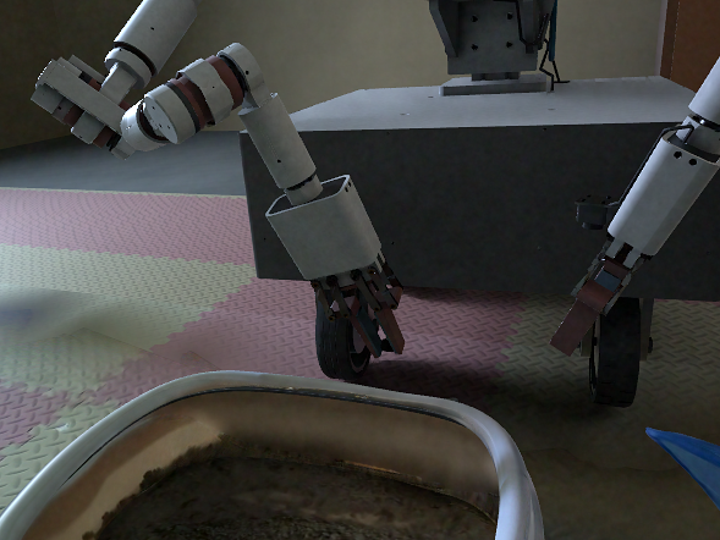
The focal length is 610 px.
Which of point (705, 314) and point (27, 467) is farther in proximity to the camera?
point (705, 314)

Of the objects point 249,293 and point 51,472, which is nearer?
point 51,472

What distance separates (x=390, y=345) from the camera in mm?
664

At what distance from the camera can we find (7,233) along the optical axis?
1857mm

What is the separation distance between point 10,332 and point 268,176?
2.415ft

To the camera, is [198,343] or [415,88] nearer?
[198,343]

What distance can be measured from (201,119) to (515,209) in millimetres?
364

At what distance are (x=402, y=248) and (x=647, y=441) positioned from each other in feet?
1.256

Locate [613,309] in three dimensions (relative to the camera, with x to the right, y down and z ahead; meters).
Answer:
(0.308, 0.048, 0.751)

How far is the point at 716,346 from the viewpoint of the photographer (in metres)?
0.966

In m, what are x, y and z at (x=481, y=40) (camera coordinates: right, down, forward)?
(0.191, -0.363, 0.975)

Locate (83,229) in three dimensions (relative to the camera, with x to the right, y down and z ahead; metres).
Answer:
(-0.840, -0.125, 1.855)

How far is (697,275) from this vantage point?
66.4 centimetres

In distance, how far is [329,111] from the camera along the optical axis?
0.905 m

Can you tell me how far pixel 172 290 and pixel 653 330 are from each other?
37.31 inches

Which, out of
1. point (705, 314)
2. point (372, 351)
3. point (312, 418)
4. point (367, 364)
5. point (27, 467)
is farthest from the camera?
point (705, 314)

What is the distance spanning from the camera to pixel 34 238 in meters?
1.787

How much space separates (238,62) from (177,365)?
0.634m

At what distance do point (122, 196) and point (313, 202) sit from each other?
1.894 meters

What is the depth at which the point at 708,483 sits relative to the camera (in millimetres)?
585

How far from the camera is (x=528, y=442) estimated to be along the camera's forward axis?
769 mm

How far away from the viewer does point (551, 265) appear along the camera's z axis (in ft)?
2.307

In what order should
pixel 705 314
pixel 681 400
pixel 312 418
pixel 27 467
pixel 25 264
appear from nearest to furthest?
pixel 312 418, pixel 27 467, pixel 681 400, pixel 705 314, pixel 25 264
